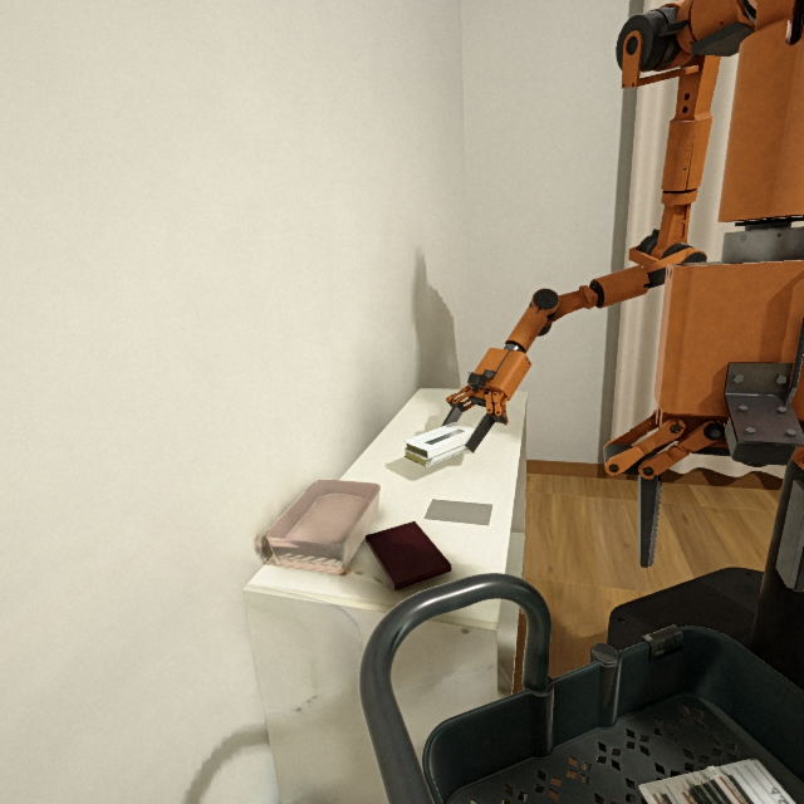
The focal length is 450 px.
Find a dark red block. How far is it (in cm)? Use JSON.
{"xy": [407, 567], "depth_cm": 53.0}
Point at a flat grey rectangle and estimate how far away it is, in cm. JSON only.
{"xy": [437, 506], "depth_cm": 66.6}
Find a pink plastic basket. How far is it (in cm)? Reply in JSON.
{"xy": [331, 533], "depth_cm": 56.8}
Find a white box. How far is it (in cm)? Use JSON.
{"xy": [447, 435], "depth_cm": 79.4}
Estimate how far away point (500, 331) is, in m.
2.031
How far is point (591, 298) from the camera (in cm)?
87.2
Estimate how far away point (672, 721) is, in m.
0.378
